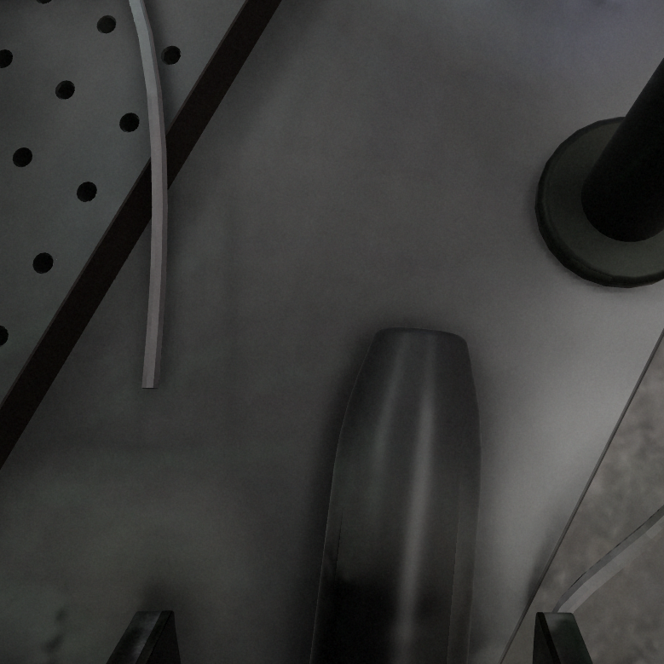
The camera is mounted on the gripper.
Along the gripper's pointing direction, how far is the fingertip plane from the spot at pixel (25,385)? In centimeters, please.
About 6.2 cm
What's the approach-axis offset to the spot at pixel (138,27) from the fingertips? In centimeters, please.
About 9.5 cm
In the left-right direction, how far is the spot at pixel (322,399) from the fingers? In centimeters, please.
1.3 cm left
Estimate how far the spot at pixel (138,27) sits to the left or right of the gripper tips. In centimeters, please.
7.1 cm left
can u tell if the spot at pixel (25,385) is left or right of gripper
Left
What is the projected distance from the fingertips to the spot at pixel (322,399) along the approach direction? In centimeters, please.
About 6.3 cm
